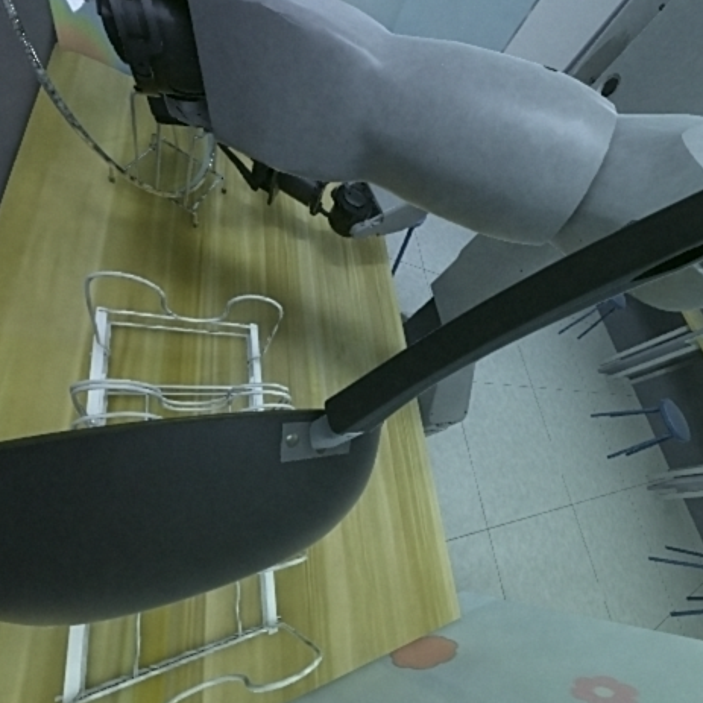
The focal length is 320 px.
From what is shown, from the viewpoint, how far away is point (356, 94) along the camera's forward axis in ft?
0.736

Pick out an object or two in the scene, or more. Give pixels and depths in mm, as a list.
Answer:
- black frying pan (170, 513): 147 mm
- white wire rack (102, 348): 418 mm

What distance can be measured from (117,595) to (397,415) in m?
0.488

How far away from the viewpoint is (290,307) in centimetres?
61.0

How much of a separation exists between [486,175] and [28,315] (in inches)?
20.58

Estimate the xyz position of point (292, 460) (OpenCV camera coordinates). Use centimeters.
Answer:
(-2.7, 6.1, 17.1)

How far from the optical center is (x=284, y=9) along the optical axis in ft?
0.692

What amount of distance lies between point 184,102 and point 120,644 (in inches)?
19.74

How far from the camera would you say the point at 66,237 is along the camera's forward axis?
1.668 feet

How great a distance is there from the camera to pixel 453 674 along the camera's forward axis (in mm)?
316

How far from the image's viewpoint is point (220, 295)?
56.3cm

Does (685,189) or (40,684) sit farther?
(40,684)

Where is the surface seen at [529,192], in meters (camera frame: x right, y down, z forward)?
(0.125, -0.103, 0.211)

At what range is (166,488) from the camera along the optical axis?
0.481 ft

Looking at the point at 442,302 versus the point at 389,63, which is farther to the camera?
the point at 442,302

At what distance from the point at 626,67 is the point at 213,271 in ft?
2.263

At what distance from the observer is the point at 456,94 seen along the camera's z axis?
0.206 metres
